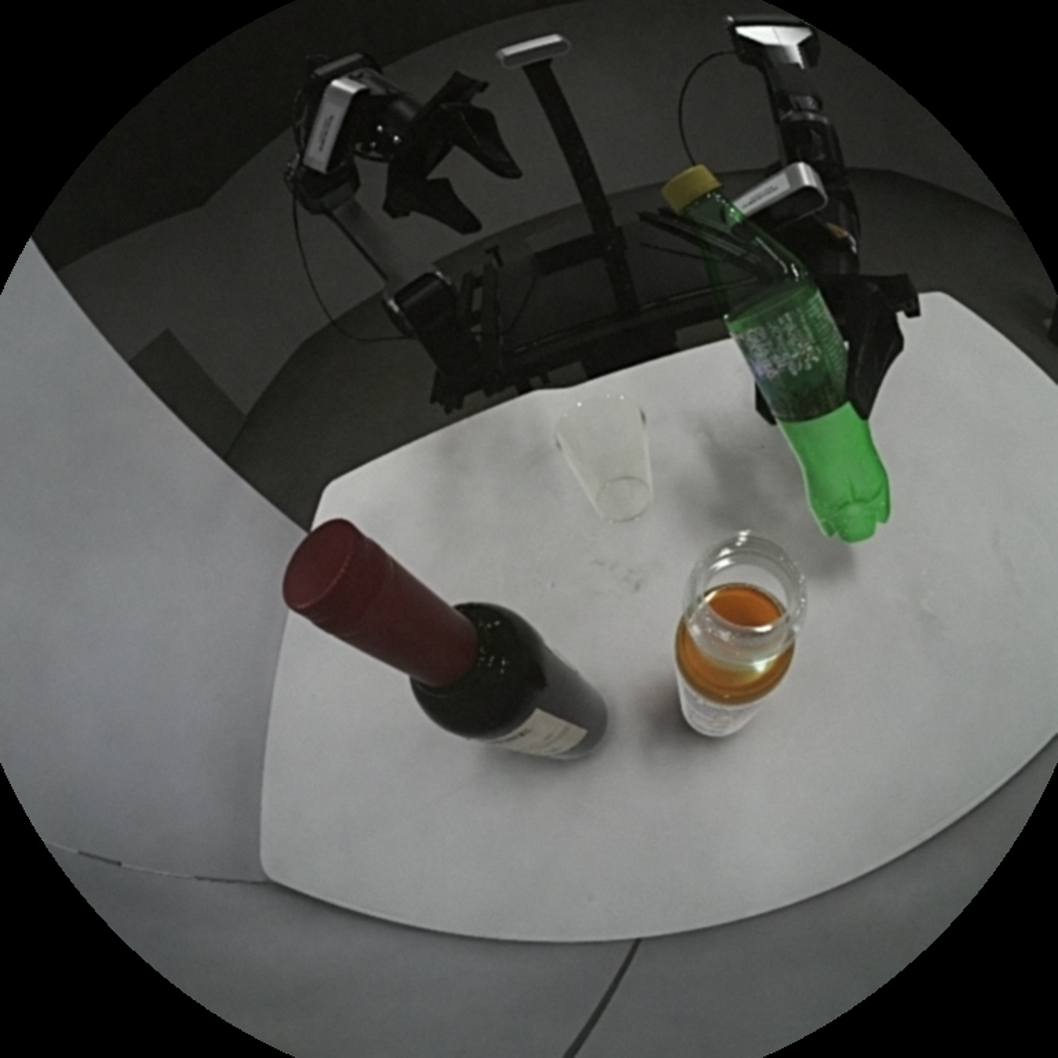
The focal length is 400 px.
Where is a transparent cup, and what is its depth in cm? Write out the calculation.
Pixel: (591, 438)
Edge pixels: (583, 400), (650, 507)
Size in the image = sqrt((650 - 583)**2 + (507 - 400)**2) = 126 px
Real size ~ 11.0 cm
Distance = focal length * real size / size in the image = 400 * 11.0 / 126 = 34.9 cm
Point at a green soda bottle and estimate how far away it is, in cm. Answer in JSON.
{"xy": [744, 287], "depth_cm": 15.0}
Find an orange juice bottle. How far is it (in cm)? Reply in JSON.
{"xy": [726, 678], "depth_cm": 12.4}
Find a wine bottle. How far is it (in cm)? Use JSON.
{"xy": [495, 667], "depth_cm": 13.9}
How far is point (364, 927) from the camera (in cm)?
18.7
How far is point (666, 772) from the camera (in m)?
0.222
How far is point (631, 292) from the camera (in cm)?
54.4
